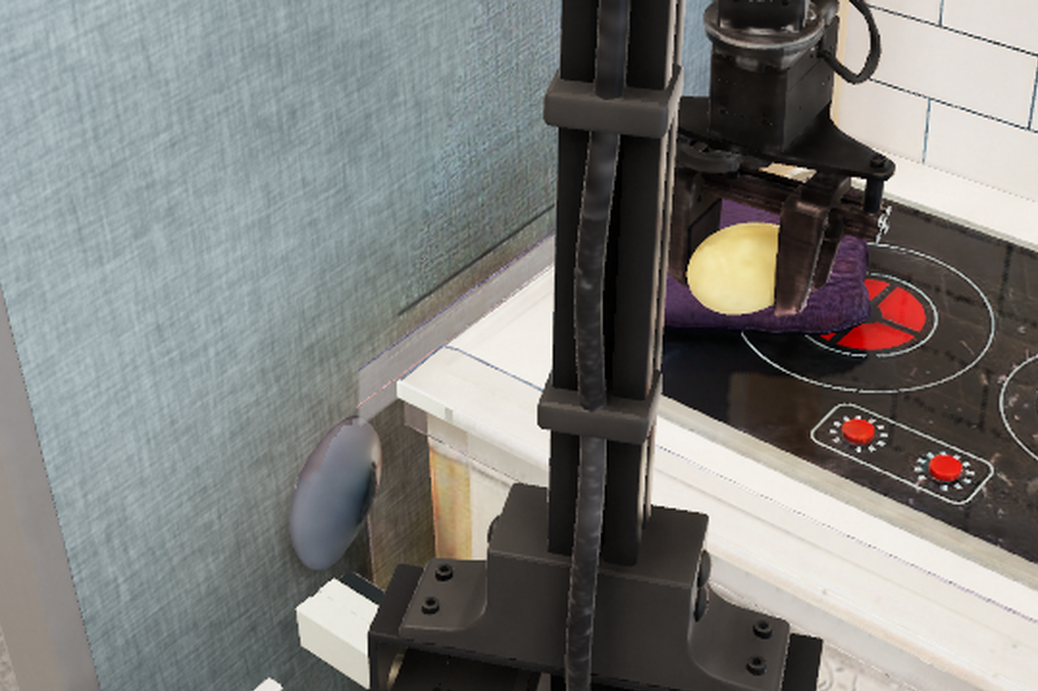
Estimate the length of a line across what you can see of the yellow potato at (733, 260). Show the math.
Actual size ≈ 3.4 cm
Edge pixels: (733, 225), (733, 313)
Apparent size = 313 - 225 = 88 px
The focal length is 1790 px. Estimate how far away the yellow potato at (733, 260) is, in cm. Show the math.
Depth = focal length * actual size / apparent size = 1790 * 3.4 / 88 = 69.2 cm
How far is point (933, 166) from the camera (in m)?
0.861
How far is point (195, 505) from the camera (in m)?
0.806
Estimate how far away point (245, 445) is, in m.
0.818
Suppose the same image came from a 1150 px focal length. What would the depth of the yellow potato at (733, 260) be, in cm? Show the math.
Depth = focal length * actual size / apparent size = 1150 * 3.4 / 88 = 44.4 cm
